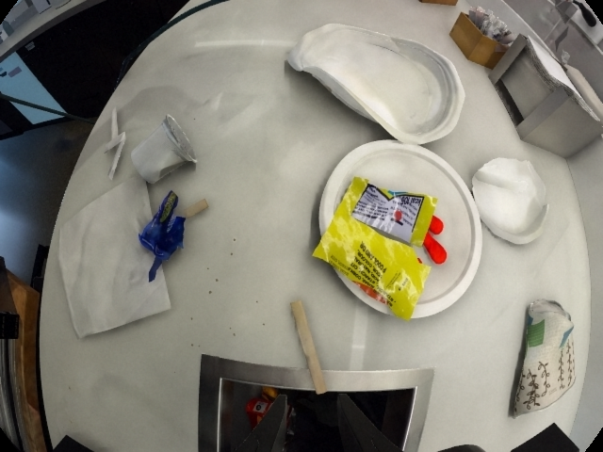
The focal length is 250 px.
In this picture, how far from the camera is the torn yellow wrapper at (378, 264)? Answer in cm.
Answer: 16.5
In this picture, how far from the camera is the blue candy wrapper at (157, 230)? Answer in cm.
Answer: 17.3
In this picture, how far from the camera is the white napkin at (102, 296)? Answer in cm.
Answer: 15.9
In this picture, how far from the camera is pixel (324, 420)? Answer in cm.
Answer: 40.7
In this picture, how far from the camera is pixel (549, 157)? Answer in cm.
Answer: 25.3
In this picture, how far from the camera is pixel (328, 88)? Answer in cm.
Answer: 20.9
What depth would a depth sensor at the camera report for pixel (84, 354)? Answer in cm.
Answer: 14.6
